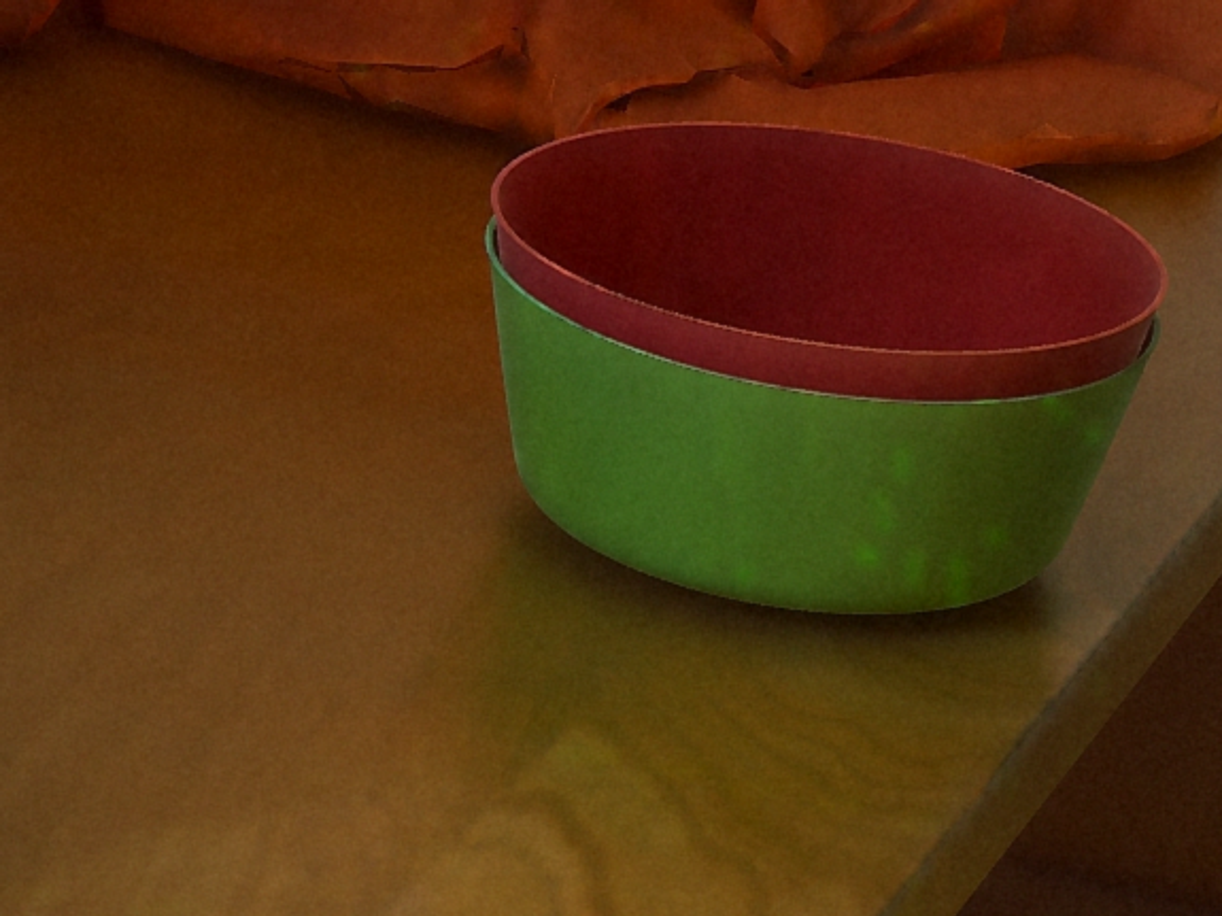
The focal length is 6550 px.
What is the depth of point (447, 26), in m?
1.334
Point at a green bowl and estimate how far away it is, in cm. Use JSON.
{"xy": [795, 513], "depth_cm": 110.6}
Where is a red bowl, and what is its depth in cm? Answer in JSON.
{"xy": [944, 281], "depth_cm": 119.8}
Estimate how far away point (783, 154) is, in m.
1.199
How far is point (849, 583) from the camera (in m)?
1.115
